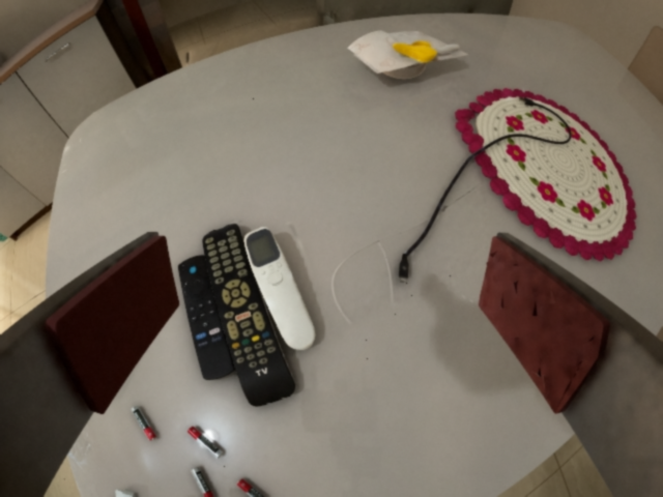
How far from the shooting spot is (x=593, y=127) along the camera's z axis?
1.516ft

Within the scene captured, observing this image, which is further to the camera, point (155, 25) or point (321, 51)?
point (155, 25)

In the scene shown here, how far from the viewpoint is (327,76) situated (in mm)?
504

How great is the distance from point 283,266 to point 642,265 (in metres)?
0.571

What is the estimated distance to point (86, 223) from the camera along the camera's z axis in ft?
1.272

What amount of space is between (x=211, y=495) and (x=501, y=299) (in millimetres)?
339

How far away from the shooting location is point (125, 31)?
113.8 cm

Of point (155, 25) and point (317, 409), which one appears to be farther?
point (155, 25)

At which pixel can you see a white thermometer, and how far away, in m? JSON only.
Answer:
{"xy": [261, 261], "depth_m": 0.315}

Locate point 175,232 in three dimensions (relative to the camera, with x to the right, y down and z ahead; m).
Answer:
(-0.206, -0.021, 0.373)

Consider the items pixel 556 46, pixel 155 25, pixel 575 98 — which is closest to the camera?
pixel 575 98

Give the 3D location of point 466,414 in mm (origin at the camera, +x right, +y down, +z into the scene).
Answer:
(142, 175, 271)

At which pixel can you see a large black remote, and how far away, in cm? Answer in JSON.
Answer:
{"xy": [247, 322], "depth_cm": 30.0}

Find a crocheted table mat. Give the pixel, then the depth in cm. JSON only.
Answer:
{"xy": [577, 202], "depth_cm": 37.3}

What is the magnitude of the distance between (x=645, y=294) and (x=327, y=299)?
510mm

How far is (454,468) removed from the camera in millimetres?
246

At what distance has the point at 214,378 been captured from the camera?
0.915ft

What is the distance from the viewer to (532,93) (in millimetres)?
486

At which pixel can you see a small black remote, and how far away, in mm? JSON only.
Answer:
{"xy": [211, 331], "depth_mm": 299}

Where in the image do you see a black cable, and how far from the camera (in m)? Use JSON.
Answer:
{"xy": [403, 272], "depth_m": 0.332}

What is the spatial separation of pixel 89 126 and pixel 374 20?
721mm

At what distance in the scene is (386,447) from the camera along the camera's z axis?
0.859 feet
